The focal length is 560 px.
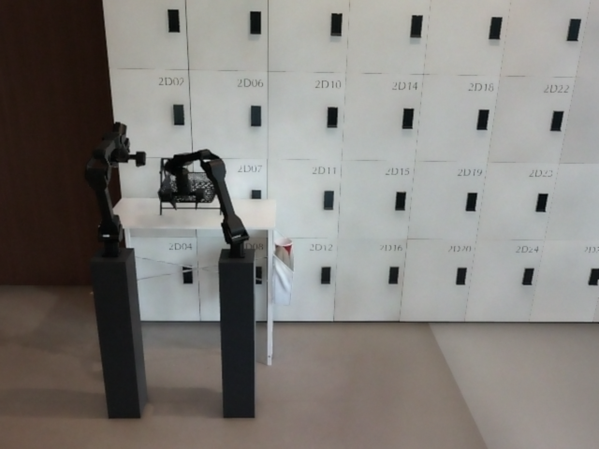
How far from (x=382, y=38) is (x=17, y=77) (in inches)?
79.87

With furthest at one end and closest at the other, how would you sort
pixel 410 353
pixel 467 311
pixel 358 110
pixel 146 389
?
1. pixel 467 311
2. pixel 410 353
3. pixel 358 110
4. pixel 146 389

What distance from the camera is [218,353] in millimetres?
2947

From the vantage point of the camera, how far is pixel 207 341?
9.986ft

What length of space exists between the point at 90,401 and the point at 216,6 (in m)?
1.914

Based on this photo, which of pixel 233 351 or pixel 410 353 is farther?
pixel 410 353

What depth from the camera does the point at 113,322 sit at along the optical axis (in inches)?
90.02

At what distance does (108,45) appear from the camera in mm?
2658

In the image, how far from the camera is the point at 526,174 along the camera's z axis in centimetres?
295.4

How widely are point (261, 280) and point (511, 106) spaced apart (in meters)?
1.581

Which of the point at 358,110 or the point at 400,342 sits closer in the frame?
the point at 358,110

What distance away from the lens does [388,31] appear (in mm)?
2676

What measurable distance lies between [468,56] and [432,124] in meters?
0.363

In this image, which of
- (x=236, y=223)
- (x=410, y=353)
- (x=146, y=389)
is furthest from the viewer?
(x=410, y=353)

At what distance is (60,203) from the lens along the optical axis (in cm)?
341.3

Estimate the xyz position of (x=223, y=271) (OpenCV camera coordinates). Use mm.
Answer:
(-302, 187, 2222)

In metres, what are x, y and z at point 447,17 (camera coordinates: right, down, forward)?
(0.704, -0.983, 2.662)

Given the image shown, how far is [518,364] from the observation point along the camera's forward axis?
9.554ft

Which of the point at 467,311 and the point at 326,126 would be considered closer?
the point at 326,126

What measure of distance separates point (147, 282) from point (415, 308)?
1.517 meters

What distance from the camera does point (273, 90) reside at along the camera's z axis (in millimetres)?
2757

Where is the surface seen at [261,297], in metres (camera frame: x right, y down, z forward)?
(-0.213, 0.414, 3.162)

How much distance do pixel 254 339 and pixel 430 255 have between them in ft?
4.034
